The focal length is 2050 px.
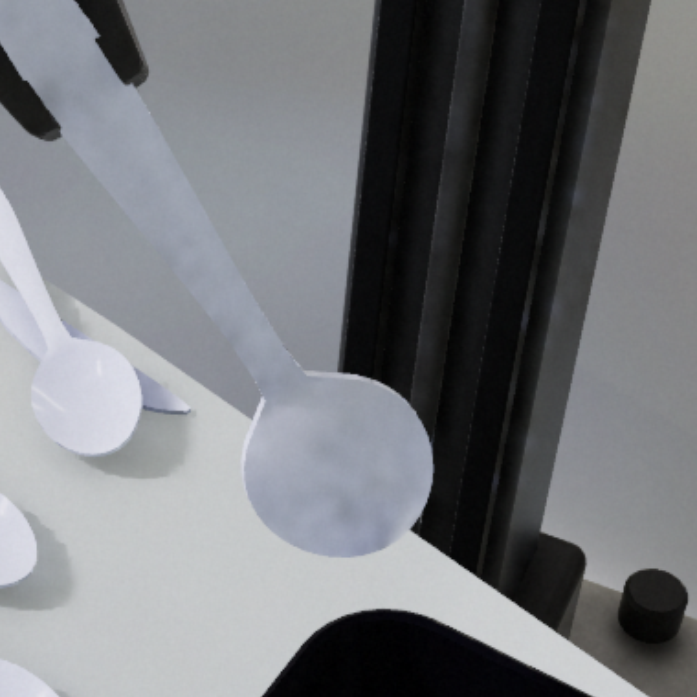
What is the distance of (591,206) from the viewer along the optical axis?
0.961 meters

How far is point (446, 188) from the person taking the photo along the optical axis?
90.4 centimetres

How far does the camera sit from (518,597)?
1.161 m

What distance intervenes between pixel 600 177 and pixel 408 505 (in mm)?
625

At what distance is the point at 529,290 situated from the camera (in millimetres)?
928

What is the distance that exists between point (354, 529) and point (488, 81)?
0.553 m

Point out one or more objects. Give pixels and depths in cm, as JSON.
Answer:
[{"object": "white plastic spoon", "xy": [314, 428], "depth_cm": 33.0}]

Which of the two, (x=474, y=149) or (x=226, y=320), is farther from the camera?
(x=474, y=149)

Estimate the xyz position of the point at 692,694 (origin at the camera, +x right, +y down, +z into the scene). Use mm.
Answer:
(207, 209, 1226)

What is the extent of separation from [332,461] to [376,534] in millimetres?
25

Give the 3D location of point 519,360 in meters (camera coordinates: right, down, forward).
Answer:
(0.081, 0.006, 0.968)

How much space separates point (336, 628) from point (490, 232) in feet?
1.799

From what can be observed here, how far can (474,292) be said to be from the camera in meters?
0.956

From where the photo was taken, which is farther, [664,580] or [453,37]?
[664,580]

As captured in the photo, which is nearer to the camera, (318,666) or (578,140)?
(318,666)

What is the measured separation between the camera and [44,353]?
2.067 ft

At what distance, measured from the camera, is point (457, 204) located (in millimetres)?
909

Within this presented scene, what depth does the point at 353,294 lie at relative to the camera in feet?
3.171
